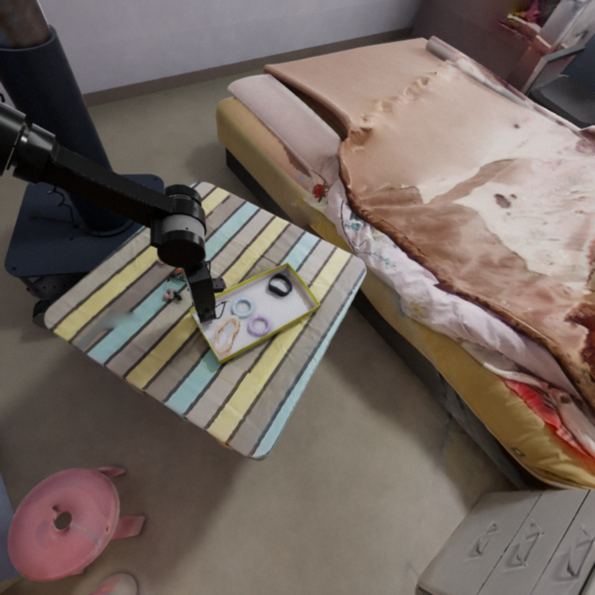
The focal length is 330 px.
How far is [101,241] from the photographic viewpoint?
45.74 inches

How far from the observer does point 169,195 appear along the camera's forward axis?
17.62 inches

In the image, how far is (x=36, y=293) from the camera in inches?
46.16

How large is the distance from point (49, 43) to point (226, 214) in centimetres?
52.8

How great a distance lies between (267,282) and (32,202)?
1.000 metres

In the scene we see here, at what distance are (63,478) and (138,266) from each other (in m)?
0.563

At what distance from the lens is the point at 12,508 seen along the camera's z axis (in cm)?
96.6

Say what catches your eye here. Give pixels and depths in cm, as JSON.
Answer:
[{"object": "pink stool", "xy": [50, 559], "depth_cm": 74.3}]

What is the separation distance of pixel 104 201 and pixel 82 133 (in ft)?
2.315

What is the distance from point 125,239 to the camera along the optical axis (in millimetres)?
1181

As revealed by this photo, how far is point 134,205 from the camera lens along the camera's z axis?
39.9 centimetres

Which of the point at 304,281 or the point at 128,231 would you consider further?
the point at 128,231

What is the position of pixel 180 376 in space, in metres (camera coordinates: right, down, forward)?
(-0.259, 0.173, 0.725)

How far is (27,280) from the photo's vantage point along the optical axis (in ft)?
3.661

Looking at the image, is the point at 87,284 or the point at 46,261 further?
the point at 46,261

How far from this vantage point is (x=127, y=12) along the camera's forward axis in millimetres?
1757

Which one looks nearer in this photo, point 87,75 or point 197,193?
point 197,193

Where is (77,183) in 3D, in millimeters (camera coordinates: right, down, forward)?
(-240, -125, 360)
